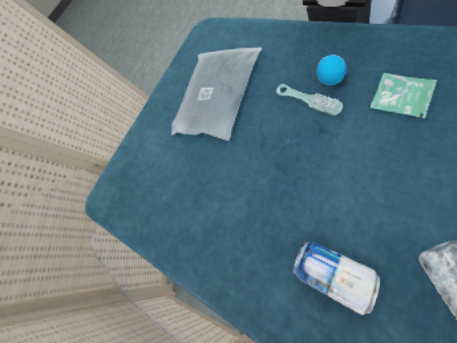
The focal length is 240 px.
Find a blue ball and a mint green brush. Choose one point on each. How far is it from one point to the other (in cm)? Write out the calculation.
Blue ball: at (328, 76), depth ≈ 50.7 cm
Mint green brush: at (316, 103), depth ≈ 52.5 cm
Gap across the image ≈ 5.8 cm
Depth gap = 52.5 − 50.7 = 1.8 cm
Straight-line distance = √(gap across the image² + depth gap²) = √(5.8² + 1.8²) = 6.1 cm
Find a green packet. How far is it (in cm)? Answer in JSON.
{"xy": [409, 100], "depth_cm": 47.0}
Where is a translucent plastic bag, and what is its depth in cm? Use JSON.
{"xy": [209, 77], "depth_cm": 66.3}
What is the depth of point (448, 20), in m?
0.649
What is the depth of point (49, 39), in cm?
93.3
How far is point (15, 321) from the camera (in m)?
0.638
